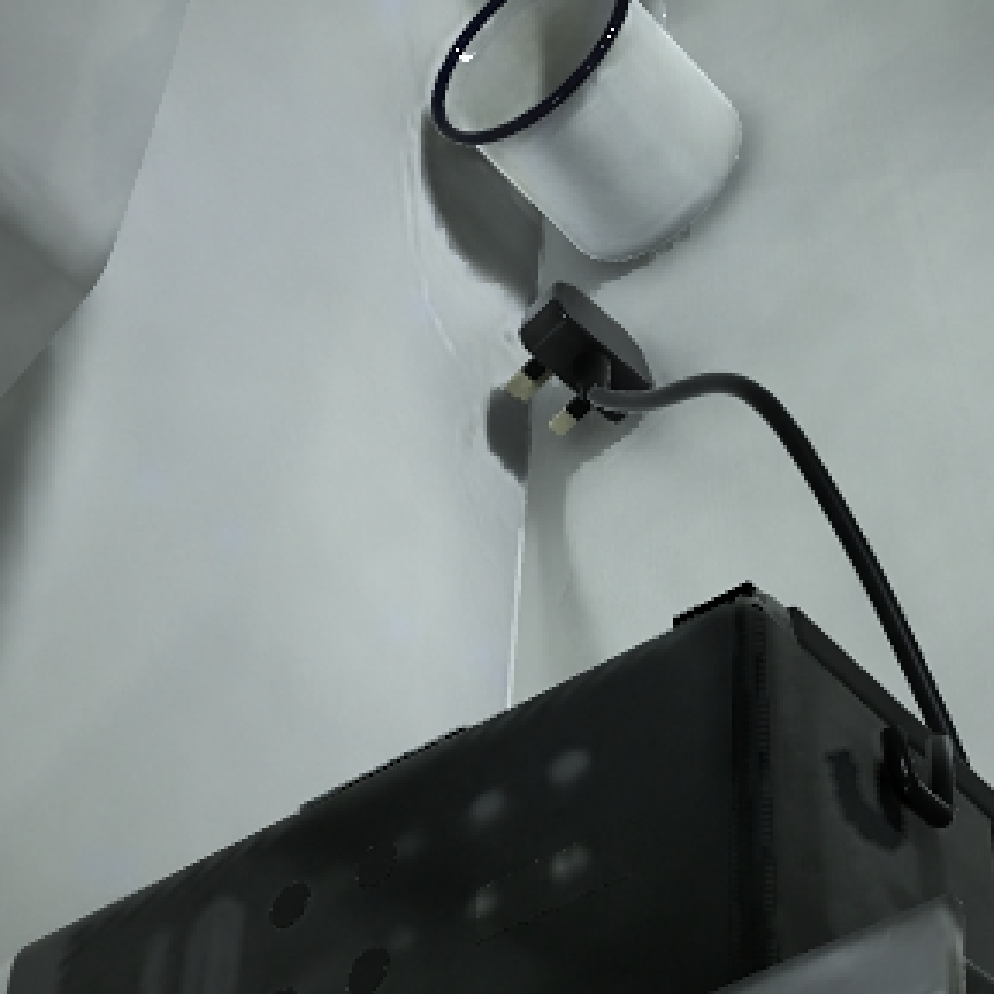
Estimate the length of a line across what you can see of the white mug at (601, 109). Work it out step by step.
True size ≈ 11.7 cm
Endpoints: (481, 10), (710, 199)
Size in pixels = √((710 − 481)² + (199 − 10)²) = 297 px
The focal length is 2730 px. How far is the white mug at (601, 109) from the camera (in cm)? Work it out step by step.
Distance from the camera = focal length × true size ÷ size in pixels = 2730 × 11.7 ÷ 297 = 107.5 cm
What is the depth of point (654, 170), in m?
1.014
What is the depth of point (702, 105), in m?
1.027
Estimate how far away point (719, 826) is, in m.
0.467
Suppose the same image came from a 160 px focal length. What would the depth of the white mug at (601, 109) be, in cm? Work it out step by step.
Distance from the camera = focal length × true size ÷ size in pixels = 160 × 11.7 ÷ 297 = 6.3 cm
